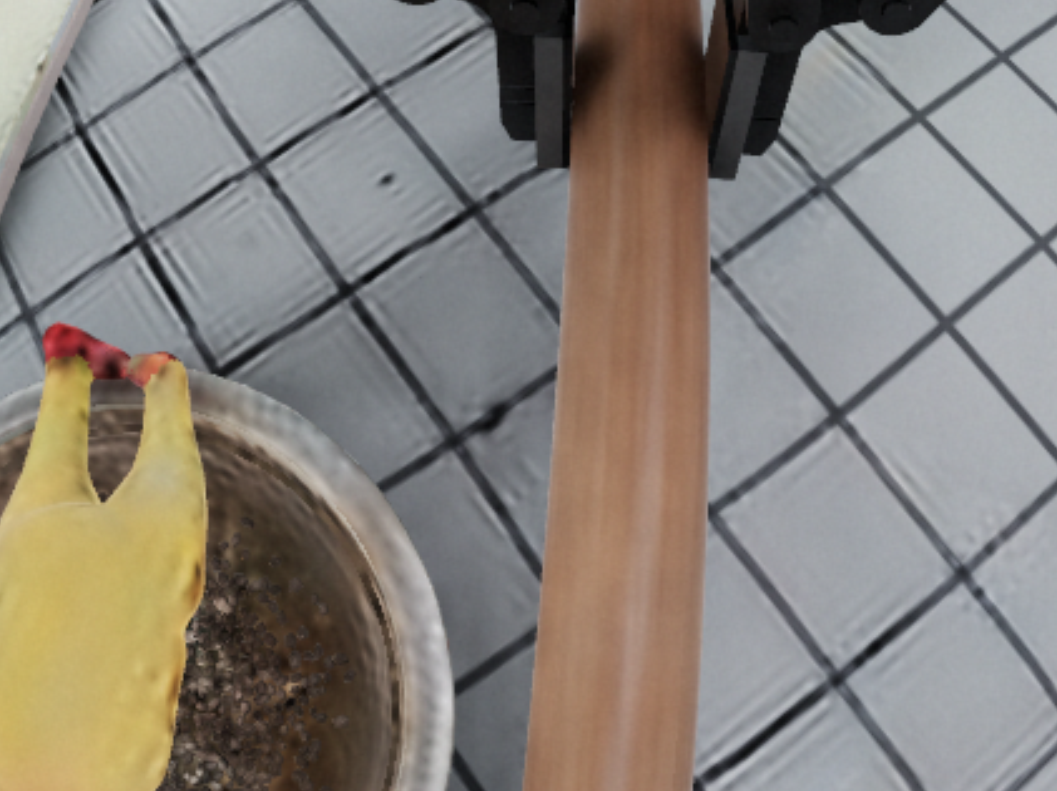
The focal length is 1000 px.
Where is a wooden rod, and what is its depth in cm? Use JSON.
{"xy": [596, 701], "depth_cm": 13.4}
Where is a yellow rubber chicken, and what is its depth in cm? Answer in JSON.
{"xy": [111, 636], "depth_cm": 14.6}
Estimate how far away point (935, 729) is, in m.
0.189
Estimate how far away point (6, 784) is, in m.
0.141
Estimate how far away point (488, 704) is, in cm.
20.4
